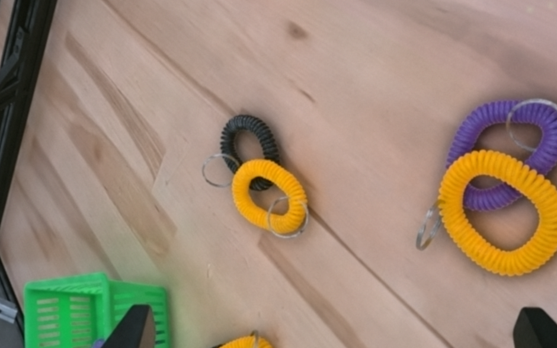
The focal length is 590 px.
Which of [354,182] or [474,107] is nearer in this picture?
[474,107]

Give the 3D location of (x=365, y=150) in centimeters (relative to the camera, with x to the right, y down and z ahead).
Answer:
(4.7, -1.2, 31.7)

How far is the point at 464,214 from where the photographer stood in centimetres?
27.2

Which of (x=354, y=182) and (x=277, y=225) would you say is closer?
(x=354, y=182)

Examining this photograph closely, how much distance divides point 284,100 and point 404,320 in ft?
0.495

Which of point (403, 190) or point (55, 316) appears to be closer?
point (403, 190)

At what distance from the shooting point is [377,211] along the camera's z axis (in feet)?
1.015

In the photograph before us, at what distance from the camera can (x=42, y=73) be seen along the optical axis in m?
0.667

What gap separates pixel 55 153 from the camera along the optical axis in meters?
0.629

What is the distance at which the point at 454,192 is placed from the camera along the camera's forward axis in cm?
25.6

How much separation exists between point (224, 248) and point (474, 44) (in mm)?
216

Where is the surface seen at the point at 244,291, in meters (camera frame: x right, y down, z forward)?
(-0.022, 0.077, 0.388)

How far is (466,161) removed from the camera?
0.814 feet

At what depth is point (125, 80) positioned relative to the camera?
520mm

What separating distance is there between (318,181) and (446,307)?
0.341 ft

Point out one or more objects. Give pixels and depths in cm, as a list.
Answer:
- yellow spring keychain (511,169): 23.6 cm
- purple spring keychain (528,111): 24.1 cm
- black spring keychain (259,125): 36.7 cm
- green basket (115,302): 41.5 cm

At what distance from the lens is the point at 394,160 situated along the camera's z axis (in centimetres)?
30.3

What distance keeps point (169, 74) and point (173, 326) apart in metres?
0.196
